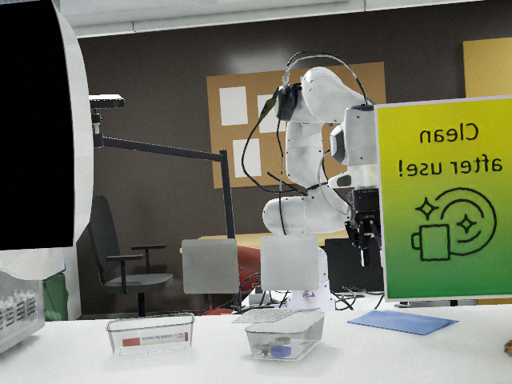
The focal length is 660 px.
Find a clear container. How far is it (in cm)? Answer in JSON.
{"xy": [164, 340], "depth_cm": 130.1}
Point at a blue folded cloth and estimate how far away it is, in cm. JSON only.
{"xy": [407, 326], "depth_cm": 137.4}
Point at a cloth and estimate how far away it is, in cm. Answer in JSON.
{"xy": [254, 317], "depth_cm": 129.2}
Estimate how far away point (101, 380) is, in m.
1.157
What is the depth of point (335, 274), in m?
2.511
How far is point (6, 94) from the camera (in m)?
1.049
